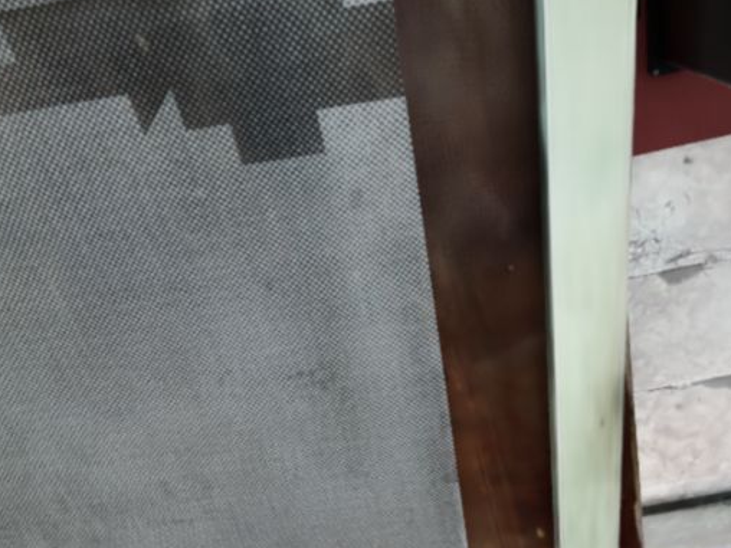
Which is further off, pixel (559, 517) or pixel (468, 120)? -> Pixel (559, 517)
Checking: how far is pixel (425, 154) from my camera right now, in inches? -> 12.6 inches
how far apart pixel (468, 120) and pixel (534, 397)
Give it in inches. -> 7.2 inches
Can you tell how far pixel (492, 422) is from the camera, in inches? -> 15.7 inches
